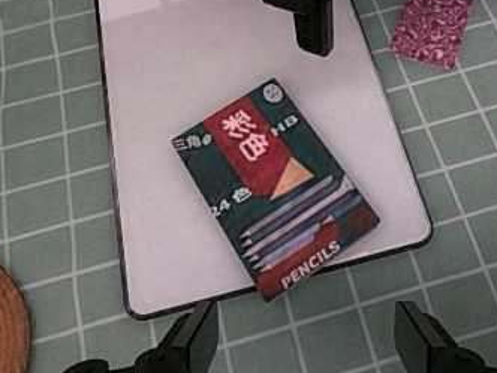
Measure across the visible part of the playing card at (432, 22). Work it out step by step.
Physical span ≈ 5.6 cm
Edge pixels: (401, 13), (463, 32)
Span in the image = sqrt((463 - 401)^2 + (32 - 13)^2) = 65 px
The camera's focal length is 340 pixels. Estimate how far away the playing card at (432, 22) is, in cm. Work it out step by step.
Depth = focal length * physical span / span in the image = 340 * 5.6 / 65 = 29.3 cm
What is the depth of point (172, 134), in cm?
26.9
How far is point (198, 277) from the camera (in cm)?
23.7
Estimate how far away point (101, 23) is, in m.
0.30
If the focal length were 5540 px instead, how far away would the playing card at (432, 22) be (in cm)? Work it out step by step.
Depth = focal length * physical span / span in the image = 5540 * 5.6 / 65 = 477.3 cm
